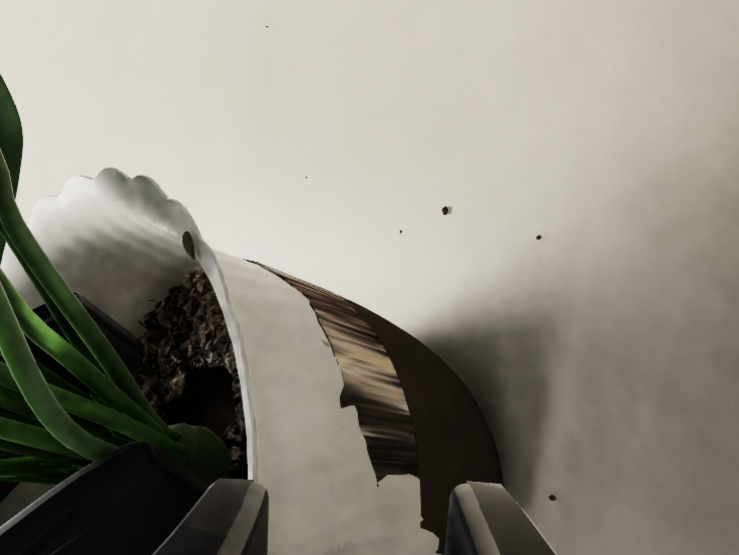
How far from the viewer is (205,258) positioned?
6.19 inches

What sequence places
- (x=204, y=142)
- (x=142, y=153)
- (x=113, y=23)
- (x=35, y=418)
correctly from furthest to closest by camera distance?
1. (x=113, y=23)
2. (x=142, y=153)
3. (x=204, y=142)
4. (x=35, y=418)

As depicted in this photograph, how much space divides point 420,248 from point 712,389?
8.5 centimetres

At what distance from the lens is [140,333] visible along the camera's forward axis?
0.768ft

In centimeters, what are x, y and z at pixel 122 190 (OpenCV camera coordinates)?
(-4.5, -1.6, 18.2)

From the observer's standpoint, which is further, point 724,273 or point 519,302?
point 519,302

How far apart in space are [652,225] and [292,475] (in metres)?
0.090

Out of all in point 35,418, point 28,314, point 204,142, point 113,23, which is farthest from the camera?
point 113,23

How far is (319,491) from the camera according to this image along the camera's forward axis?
158 mm

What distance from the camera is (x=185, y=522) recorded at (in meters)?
0.106

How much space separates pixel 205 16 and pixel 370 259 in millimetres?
130

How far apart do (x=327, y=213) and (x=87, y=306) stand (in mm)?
105

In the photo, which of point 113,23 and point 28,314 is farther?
point 113,23

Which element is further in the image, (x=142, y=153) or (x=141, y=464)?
(x=142, y=153)

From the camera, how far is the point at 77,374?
0.537 ft

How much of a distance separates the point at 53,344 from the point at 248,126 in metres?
0.165

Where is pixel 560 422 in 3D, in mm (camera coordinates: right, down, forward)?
(39, 30, 207)

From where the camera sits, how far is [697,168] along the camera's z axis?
0.193 m

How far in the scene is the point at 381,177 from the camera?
0.260 m

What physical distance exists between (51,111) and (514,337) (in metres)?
0.273

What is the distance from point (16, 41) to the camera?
0.464 m

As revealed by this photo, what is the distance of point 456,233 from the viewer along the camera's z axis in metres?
0.237

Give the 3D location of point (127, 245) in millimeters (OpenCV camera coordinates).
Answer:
(-49, -7, 206)
